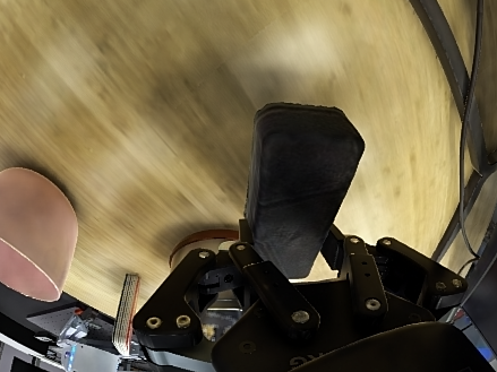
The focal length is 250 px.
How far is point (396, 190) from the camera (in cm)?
23.4
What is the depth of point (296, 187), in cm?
11.8
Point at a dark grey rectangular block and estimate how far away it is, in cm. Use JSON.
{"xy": [300, 169], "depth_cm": 11.1}
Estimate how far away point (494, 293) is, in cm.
22.3
